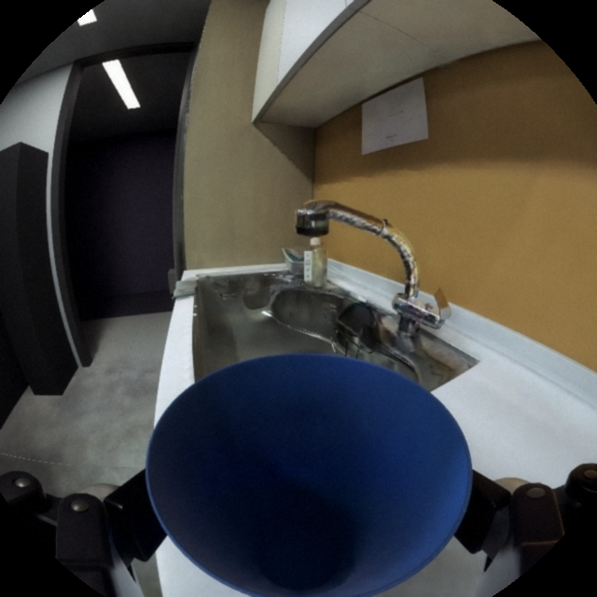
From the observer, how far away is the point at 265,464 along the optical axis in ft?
0.35

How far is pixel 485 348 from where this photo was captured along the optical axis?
1.298 feet

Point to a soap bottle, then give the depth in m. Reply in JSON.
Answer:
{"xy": [312, 271], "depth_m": 0.826}

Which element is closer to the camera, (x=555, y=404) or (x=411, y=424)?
(x=411, y=424)

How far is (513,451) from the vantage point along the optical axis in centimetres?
16.4

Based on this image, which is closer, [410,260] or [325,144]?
[410,260]

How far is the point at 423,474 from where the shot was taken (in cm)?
6.1

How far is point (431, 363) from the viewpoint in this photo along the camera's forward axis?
390mm

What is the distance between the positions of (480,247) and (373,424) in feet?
1.72

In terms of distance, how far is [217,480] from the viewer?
0.08m

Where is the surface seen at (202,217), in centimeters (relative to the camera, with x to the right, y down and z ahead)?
(-41.2, -34.7, 96.3)

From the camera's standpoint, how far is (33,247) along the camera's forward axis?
90.9 centimetres

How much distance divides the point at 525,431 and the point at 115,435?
5.435ft

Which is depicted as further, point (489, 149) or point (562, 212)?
point (489, 149)

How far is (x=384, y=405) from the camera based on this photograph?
8.7 centimetres

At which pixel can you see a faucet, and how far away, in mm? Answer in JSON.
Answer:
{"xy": [324, 209], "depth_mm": 385}

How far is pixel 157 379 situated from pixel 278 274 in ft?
4.17

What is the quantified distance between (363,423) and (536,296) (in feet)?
1.59

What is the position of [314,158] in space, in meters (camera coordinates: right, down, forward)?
(0.080, -0.684, 1.060)
